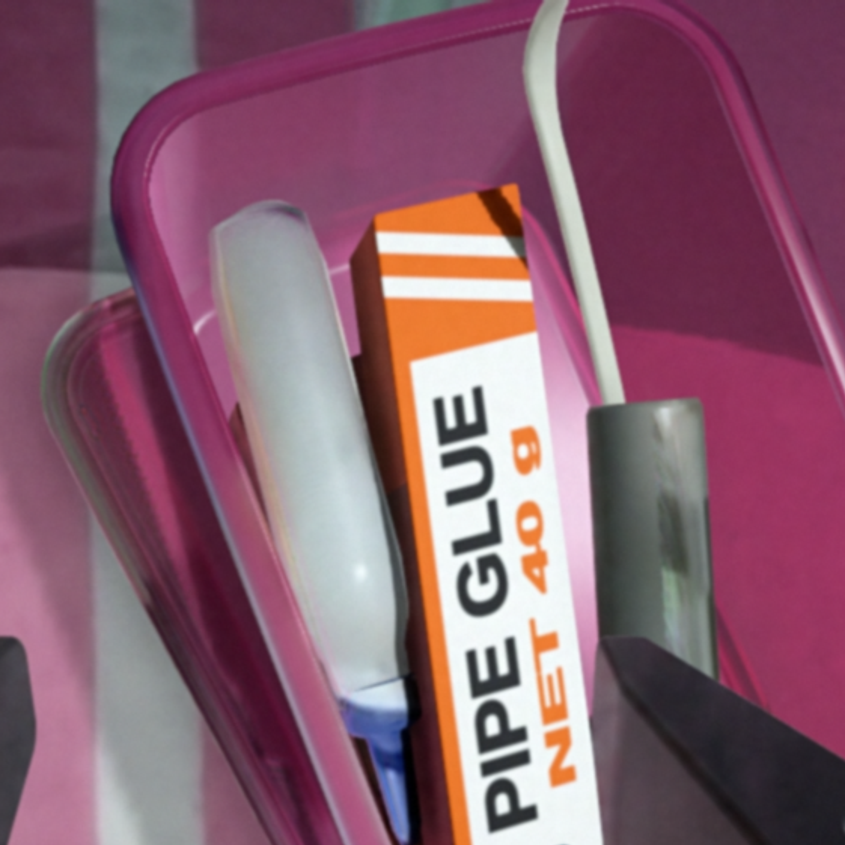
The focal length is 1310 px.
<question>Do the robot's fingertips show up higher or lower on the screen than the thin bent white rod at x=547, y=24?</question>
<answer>Lower.</answer>
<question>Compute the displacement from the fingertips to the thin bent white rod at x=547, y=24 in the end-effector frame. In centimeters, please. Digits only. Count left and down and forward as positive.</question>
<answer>(-2.8, -5.1, +12.6)</answer>
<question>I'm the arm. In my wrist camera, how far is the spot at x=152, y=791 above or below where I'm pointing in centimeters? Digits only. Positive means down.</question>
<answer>+9.1</answer>
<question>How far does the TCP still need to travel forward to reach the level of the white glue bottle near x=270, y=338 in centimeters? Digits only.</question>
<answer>13.1</answer>
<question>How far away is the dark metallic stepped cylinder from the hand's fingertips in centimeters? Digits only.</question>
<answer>12.4</answer>
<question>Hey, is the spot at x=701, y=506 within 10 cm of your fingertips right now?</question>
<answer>Nope.</answer>
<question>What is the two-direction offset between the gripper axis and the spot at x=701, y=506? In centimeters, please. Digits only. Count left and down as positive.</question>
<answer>(-5.7, +2.6)</answer>
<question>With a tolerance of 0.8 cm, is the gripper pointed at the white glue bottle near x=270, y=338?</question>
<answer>Nope.</answer>
